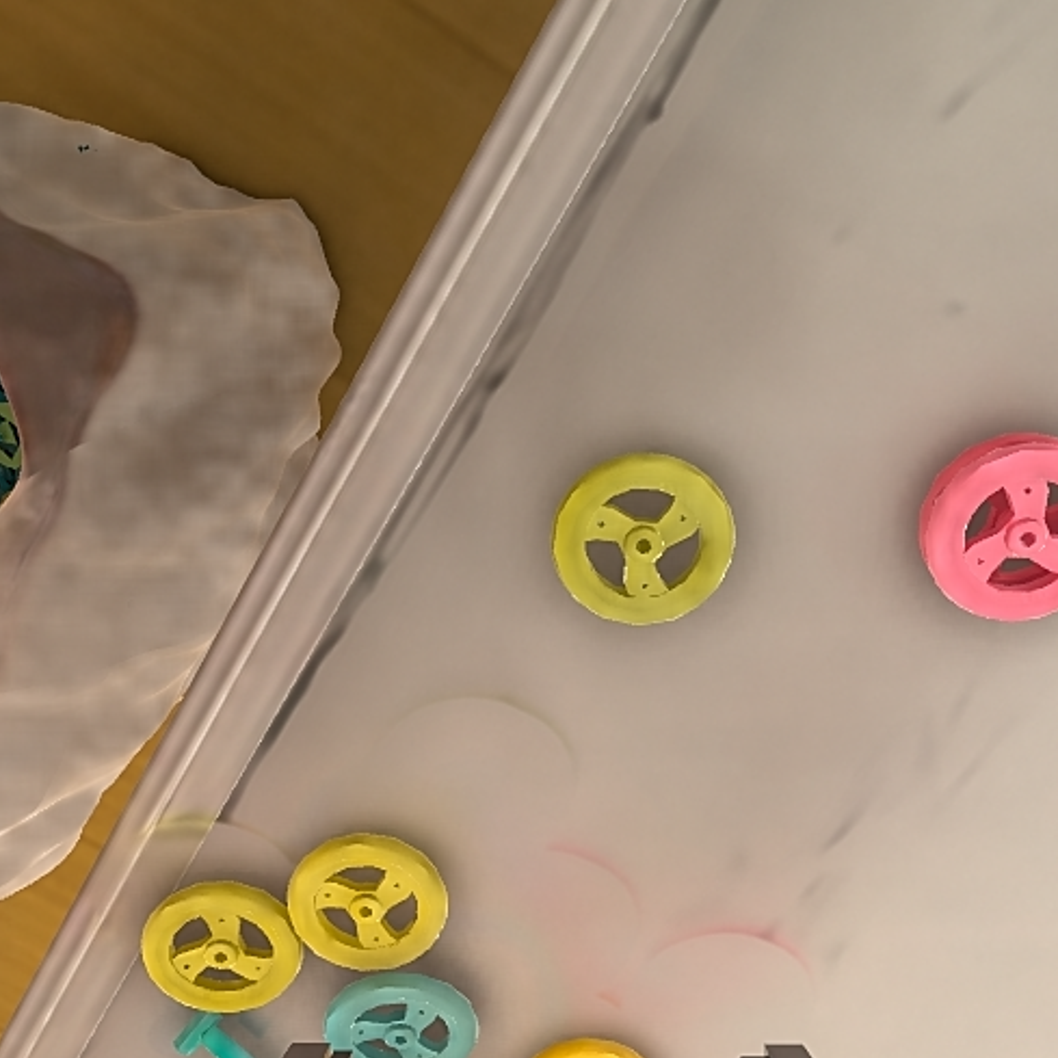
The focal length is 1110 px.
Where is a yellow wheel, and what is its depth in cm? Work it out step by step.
Position in the image: (323, 937)
Endpoints: (287, 902), (447, 902)
Apparent size = 447 - 287 = 160 px
True size ≈ 3.0 cm
Depth = focal length × true size / apparent size = 1110 × 3.0 / 160 = 20.8 cm
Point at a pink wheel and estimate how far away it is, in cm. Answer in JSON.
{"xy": [998, 470], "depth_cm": 17.4}
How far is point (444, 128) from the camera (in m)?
0.615
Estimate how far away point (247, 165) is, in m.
0.622
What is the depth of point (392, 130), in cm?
61.5
